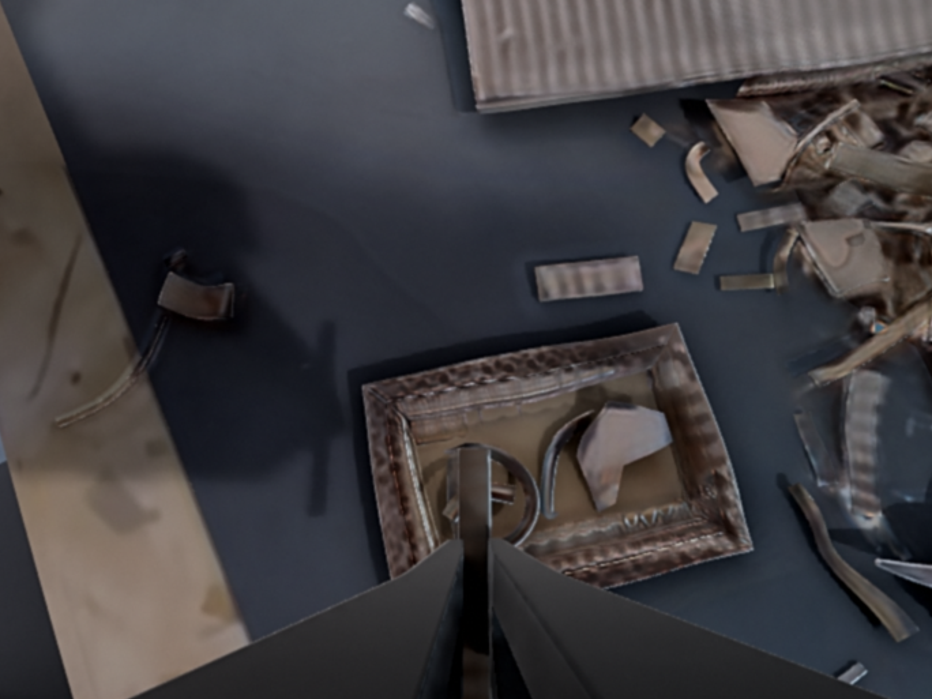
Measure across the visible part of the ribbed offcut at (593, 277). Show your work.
Real span: about 3.3 cm
Opposite edges: (537, 284), (640, 273)
Span in the image = sqrt((640 - 537)^2 + (284 - 273)^2) = 104 px
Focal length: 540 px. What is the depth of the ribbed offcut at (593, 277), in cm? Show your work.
Distance = focal length * real span / span in the image = 540 * 3.3 / 104 = 17.1 cm
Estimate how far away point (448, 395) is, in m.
0.155
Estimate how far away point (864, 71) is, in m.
0.187
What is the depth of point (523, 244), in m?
0.177
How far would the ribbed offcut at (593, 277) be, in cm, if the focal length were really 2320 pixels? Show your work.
Distance = focal length * real span / span in the image = 2320 * 3.3 / 104 = 73.6 cm
